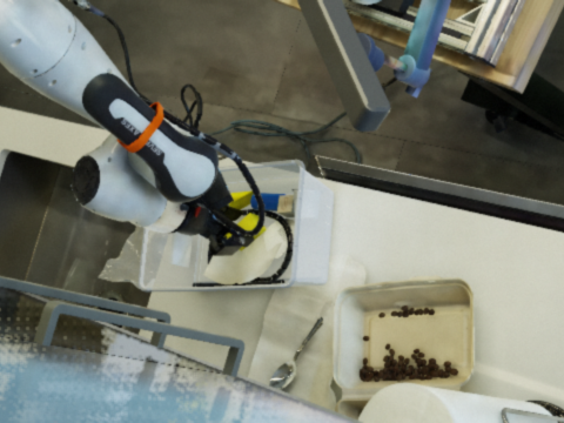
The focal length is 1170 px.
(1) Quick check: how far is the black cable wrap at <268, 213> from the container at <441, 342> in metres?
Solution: 0.40 metres.
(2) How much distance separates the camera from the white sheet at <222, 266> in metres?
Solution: 1.97 metres.
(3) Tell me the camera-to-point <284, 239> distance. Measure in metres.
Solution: 1.91 metres.
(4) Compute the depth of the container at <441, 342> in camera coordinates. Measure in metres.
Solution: 1.69 metres.
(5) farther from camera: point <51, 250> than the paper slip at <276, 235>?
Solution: Yes.
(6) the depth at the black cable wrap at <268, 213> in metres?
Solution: 1.93 metres.
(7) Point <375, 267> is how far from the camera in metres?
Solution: 1.79 metres.
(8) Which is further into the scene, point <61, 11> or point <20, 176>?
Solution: Point <20, 176>.
